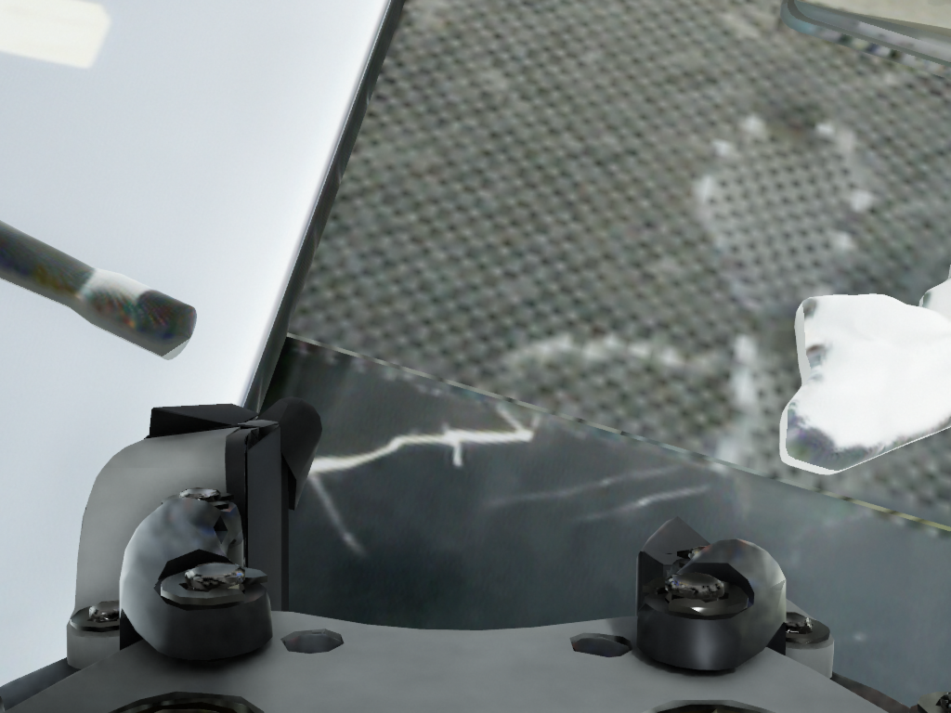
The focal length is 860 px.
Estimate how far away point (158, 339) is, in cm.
20.9
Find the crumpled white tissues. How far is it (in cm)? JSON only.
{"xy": [862, 394], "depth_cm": 22.7}
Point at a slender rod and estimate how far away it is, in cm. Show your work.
Position in the image: (132, 299)
Opposite edges: (78, 315), (100, 269)
Apparent span = sqrt((100 - 78)^2 + (315 - 269)^2) = 51 px
Physical span ≈ 1.3 cm
Depth = focal length * physical span / apparent span = 860 * 1.3 / 51 = 21.9 cm
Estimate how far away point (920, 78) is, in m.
0.30
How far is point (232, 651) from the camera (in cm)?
7.0
